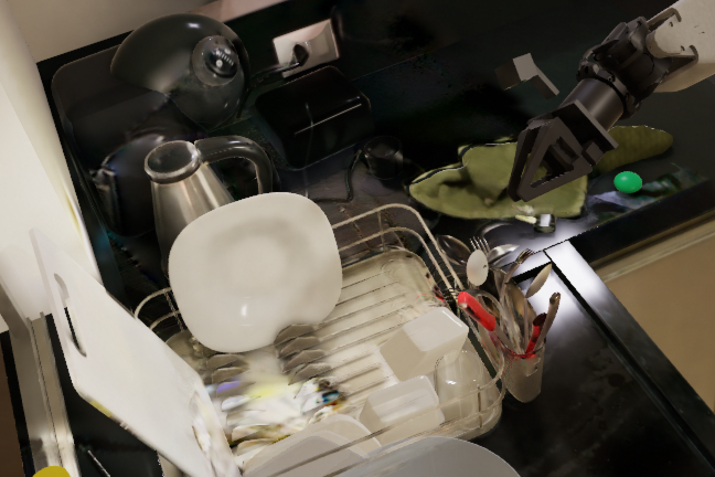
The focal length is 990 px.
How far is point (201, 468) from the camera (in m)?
1.13
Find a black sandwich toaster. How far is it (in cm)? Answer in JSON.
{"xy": [298, 119], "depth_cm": 166.2}
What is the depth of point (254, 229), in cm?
133.0
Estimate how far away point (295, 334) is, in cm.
139.3
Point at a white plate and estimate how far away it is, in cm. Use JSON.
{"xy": [227, 292], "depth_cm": 136.5}
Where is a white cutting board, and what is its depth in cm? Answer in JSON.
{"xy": [160, 415], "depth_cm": 110.0}
